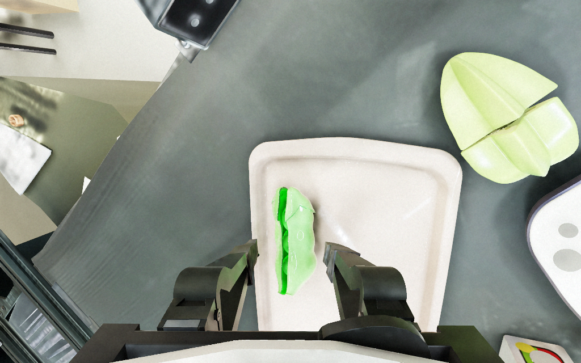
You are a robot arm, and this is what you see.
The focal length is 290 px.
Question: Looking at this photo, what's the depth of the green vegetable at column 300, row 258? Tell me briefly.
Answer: It's 0.219 m away.

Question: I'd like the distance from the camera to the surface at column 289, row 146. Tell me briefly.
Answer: Roughly 0.210 m.

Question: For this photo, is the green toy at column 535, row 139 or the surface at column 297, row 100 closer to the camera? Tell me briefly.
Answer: The green toy at column 535, row 139 is nearer the lens.

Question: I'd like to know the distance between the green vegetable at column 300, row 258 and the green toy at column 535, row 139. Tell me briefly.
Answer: ~0.159 m

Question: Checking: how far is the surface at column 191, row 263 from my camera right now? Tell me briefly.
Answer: The surface at column 191, row 263 sits about 0.295 m away.

